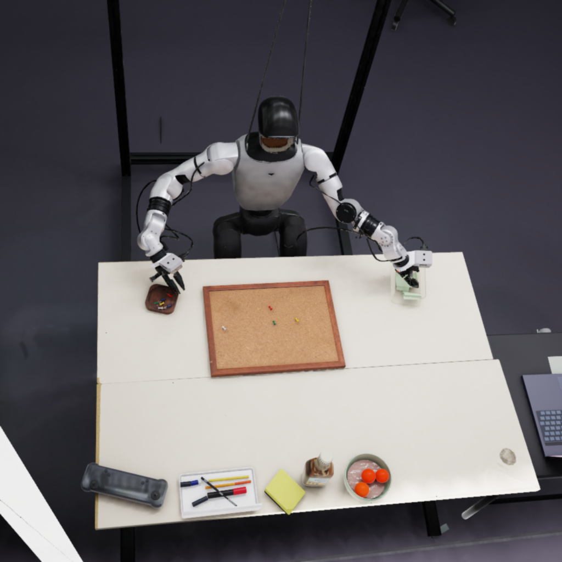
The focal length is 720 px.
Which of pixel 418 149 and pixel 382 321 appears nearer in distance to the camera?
pixel 382 321

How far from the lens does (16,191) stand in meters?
3.264

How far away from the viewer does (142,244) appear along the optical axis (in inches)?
82.47

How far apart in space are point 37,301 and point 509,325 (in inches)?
80.77

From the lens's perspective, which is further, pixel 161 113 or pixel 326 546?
pixel 161 113

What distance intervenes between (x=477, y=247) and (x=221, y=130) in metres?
1.383

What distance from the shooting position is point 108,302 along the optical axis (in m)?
2.166

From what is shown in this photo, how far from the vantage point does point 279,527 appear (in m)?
2.645

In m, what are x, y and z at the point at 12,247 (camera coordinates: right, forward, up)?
(-1.156, 3.110, 0.145)

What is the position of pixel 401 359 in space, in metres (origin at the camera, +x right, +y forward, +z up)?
(0.366, 2.196, -0.239)

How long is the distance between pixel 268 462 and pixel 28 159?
2.092 m

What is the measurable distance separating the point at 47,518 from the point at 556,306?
2.509 meters

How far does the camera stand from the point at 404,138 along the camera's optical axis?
375.5cm

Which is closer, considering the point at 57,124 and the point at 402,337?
the point at 402,337

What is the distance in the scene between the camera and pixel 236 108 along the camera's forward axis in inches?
145.97

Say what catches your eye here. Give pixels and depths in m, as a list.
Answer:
- brown tray [152, 297]: 2.182 m
- dark grey remote controller [152, 497]: 1.846 m
- cork board [249, 347]: 2.134 m
- yellow sponge [284, 498]: 1.900 m
- white open pen case [191, 494]: 1.894 m

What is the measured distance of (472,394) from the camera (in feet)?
7.101

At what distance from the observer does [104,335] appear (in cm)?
210.9
